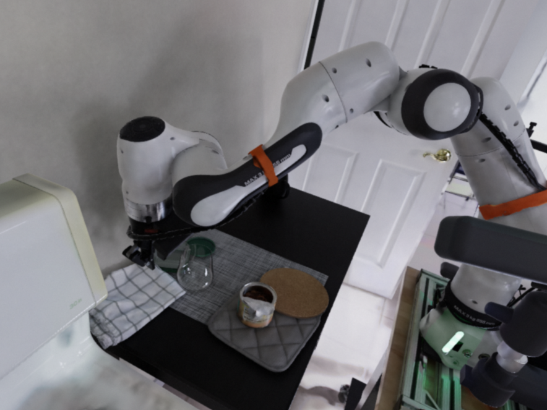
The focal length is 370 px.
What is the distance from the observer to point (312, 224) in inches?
49.64

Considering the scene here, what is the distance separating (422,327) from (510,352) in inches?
25.97

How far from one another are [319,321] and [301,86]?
0.56 m

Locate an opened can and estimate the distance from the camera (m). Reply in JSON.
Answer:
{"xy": [254, 310], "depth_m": 0.785}

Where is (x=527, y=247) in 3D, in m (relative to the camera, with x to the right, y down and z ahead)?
(0.159, 0.026, 0.233)

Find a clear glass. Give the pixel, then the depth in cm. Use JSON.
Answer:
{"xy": [188, 276], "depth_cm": 84.0}

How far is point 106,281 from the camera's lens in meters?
0.81

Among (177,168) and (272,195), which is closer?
(177,168)

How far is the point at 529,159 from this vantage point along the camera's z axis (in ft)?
2.04

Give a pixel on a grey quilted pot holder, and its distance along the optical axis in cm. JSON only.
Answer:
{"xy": [282, 343], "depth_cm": 80.0}

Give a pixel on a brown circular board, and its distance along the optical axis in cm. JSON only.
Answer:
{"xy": [303, 303], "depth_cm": 90.6}

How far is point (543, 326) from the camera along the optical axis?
9.95 inches

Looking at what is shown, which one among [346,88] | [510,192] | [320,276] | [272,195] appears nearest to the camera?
[346,88]

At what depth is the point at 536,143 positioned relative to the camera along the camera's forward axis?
44.73 inches

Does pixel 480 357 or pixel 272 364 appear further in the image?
pixel 480 357

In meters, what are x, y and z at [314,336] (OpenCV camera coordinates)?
(0.093, 0.307, 0.849)

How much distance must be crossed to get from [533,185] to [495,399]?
1.490ft

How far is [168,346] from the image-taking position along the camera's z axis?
75.5 cm

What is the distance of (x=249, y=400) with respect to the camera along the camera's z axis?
690 mm

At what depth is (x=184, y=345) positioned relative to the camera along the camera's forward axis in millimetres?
764

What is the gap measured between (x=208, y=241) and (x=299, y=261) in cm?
27.6
